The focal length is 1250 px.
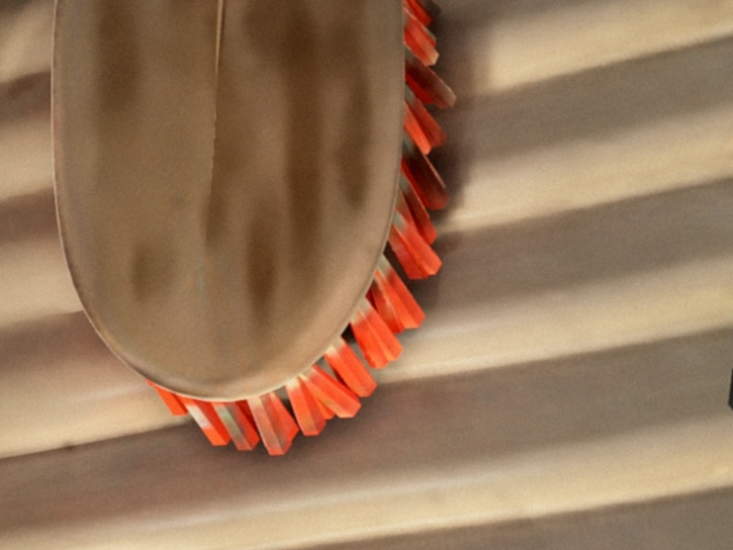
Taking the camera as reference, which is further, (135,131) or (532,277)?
(532,277)

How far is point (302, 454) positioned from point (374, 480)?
15mm

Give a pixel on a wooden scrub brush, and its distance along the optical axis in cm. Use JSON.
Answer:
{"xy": [177, 68], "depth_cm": 21.1}

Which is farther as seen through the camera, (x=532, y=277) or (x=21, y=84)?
(x=21, y=84)

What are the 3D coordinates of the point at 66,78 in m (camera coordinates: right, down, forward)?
(-0.050, -0.033, 0.208)

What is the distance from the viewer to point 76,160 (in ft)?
0.673

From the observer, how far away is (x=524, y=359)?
0.235 metres

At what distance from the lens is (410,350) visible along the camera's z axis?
0.781 ft

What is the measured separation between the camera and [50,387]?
0.244m

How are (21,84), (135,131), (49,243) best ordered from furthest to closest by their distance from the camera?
1. (21,84)
2. (49,243)
3. (135,131)

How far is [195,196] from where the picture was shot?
0.206m

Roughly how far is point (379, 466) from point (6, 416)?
3.01 inches

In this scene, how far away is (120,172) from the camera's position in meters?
0.206

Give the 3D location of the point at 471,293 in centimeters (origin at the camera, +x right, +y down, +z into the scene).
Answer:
(1.9, 0.3, 23.6)

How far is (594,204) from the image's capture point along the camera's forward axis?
241mm

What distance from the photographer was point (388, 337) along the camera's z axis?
0.732 feet

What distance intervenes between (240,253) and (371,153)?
0.088ft

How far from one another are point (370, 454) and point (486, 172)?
0.058m
